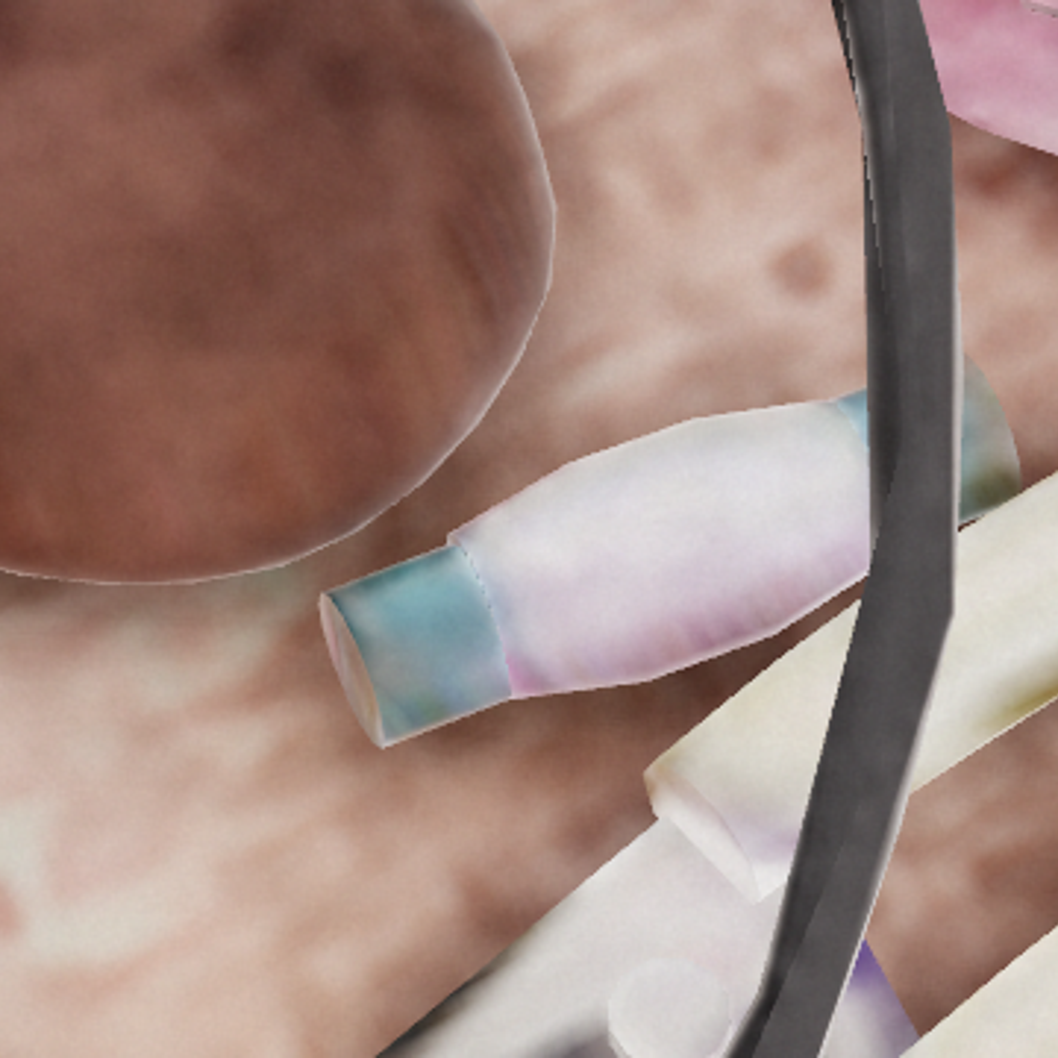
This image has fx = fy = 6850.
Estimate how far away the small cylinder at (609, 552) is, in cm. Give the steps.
Physical size ≈ 1.9 cm
Edge pixels: (577, 461), (654, 678)
Size in the image = √((654 − 577)² + (678 − 461)²) = 230 px
Depth = focal length × physical size / size in the image = 6850 × 1.9 / 230 = 56.6 cm
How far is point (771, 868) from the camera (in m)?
0.54
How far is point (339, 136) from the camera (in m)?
0.55
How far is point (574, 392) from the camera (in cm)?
57.8
